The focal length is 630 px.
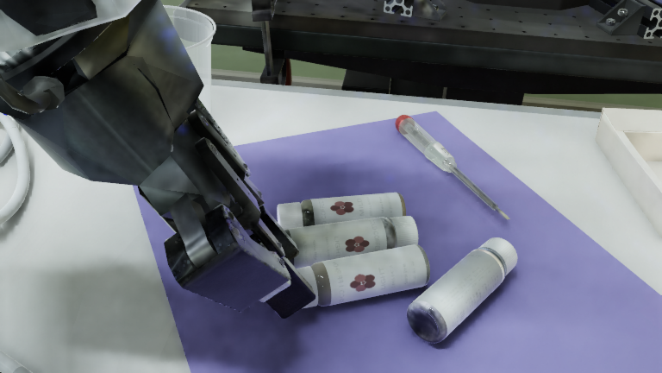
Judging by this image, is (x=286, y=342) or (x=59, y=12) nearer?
(x=59, y=12)

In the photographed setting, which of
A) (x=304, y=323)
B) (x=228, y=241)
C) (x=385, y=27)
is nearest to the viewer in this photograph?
(x=228, y=241)

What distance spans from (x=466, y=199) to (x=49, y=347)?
0.27 meters

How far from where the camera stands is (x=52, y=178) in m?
0.44

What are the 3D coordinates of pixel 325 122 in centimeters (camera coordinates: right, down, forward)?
(-0.5, -5.3, 52.1)

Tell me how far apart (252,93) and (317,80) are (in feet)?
5.59

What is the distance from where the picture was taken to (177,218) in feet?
0.76

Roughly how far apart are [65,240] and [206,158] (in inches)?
6.92

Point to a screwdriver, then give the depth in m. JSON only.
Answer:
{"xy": [421, 142], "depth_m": 0.470}

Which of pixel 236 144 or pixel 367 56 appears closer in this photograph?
pixel 236 144

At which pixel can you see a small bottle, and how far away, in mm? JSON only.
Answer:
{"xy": [340, 278], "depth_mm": 328}

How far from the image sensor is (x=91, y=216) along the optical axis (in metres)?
0.40

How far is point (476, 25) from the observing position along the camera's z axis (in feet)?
2.04

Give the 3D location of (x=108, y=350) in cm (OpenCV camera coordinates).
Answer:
(-11.1, 8.2, 31.2)

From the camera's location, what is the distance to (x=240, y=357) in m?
0.31

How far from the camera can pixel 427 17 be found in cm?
63.0

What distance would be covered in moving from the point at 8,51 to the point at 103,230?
22.2 centimetres

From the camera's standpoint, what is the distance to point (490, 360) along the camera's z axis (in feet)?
1.03

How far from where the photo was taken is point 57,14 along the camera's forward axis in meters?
0.16
